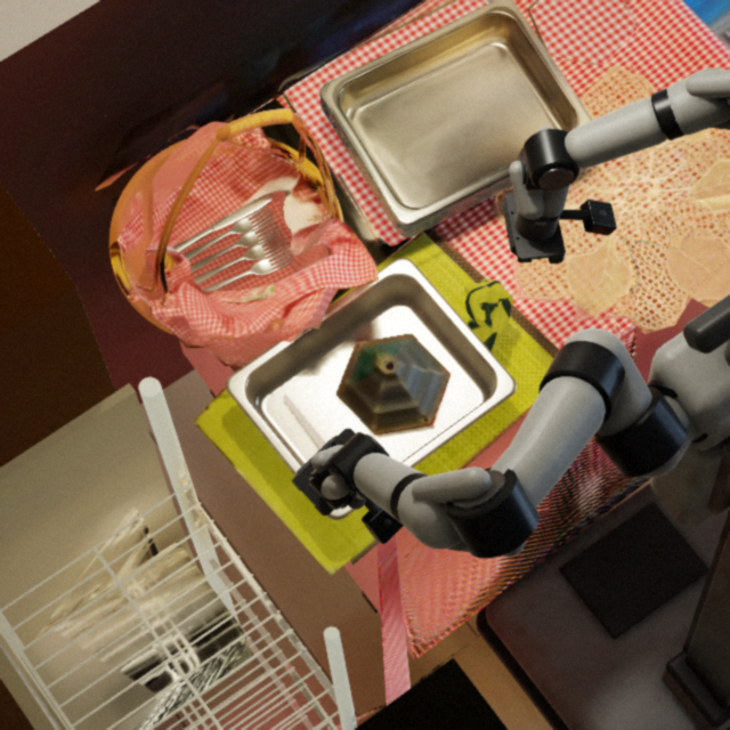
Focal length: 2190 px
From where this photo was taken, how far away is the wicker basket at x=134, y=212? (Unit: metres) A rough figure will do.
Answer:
Approximately 3.2 m
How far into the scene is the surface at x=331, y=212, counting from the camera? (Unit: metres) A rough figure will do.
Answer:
Approximately 3.1 m
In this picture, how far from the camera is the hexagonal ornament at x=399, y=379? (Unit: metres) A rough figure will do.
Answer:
Approximately 3.1 m
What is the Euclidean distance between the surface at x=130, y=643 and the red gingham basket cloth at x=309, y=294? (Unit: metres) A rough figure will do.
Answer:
Approximately 0.6 m
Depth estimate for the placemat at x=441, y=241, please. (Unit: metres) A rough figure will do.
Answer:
Approximately 3.2 m
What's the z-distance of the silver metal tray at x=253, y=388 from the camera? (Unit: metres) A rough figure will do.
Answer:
Approximately 3.1 m
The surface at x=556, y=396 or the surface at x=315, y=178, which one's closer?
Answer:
The surface at x=556, y=396
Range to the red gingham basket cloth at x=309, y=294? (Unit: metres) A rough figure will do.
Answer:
Approximately 3.0 m
